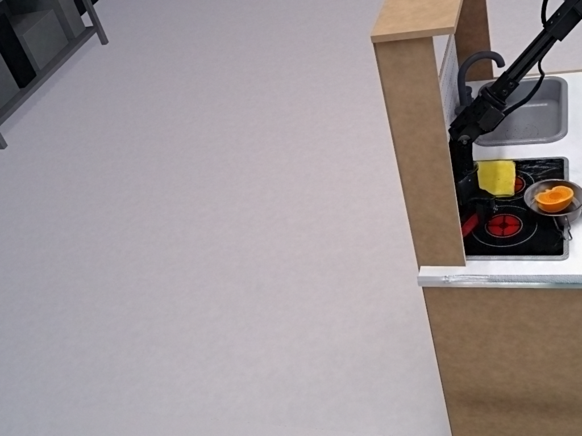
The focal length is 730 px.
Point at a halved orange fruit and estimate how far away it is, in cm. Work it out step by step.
Position in the image: (549, 198)
Endpoints: (537, 204), (573, 194)
Span in the image = sqrt((573 - 537)**2 + (204 - 194)**2) = 37 px
Real span ~ 5.9 cm
Distance = focal length * real span / span in the image = 730 * 5.9 / 37 = 116.4 cm
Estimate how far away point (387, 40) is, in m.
0.95
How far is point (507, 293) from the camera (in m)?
1.18
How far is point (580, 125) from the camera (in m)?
1.40
